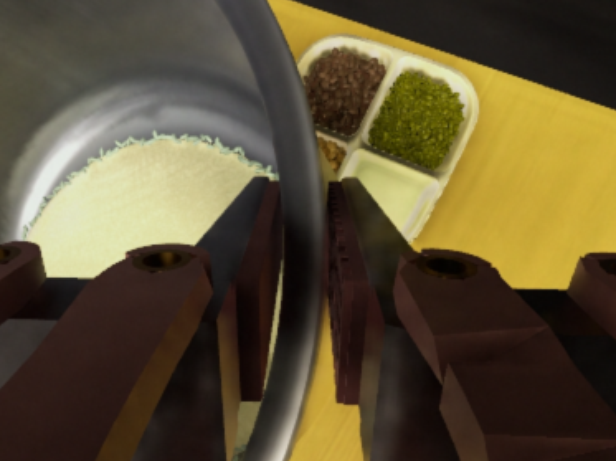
**From the fingertips, how far forward (along the gripper axis) is the white divided dish at [408, 192]?**
about 27.8 cm

**Does the white divided dish at [408, 192] lie on the left-hand or right-hand side of the gripper?**
right

